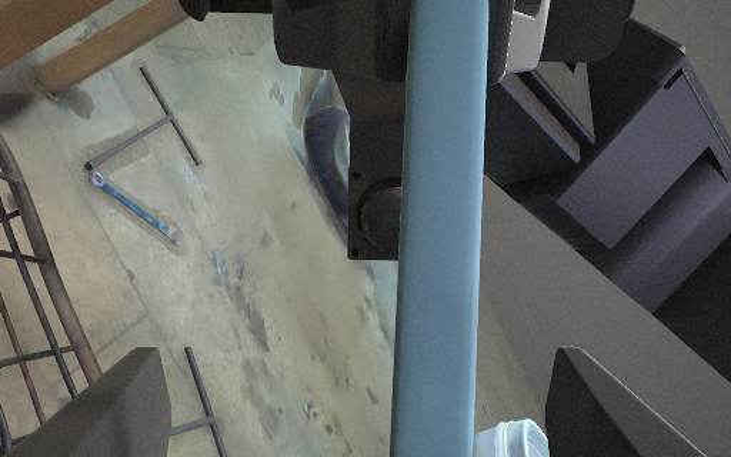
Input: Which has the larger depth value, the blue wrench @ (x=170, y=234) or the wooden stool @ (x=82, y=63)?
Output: The blue wrench.
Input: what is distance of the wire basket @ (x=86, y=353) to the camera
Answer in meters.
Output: 0.368 meters.
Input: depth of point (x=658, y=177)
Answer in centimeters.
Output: 39.3 centimeters.
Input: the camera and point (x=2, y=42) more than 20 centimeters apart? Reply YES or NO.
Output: YES.
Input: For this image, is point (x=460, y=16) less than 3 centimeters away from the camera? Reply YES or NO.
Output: NO.
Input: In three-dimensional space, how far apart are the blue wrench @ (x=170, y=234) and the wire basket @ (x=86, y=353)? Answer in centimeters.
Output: 61.6 centimeters.
